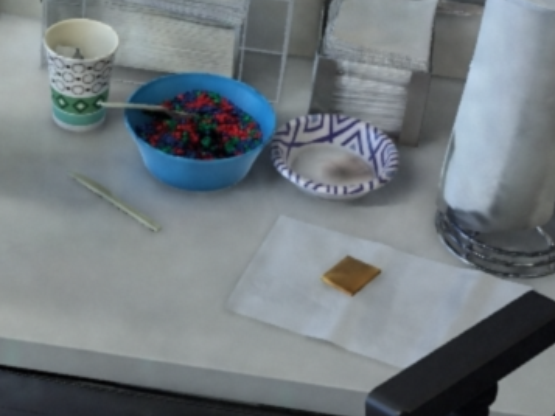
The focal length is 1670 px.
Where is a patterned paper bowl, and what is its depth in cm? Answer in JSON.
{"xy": [311, 162], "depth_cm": 198.3}
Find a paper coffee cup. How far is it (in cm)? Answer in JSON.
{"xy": [78, 95], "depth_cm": 195.0}
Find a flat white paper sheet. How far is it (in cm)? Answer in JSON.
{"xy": [288, 278], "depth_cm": 180.6}
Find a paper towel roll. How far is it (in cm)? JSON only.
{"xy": [537, 27], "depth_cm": 171.1}
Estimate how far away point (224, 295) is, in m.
1.777
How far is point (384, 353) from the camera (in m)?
1.726
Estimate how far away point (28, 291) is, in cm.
175.3
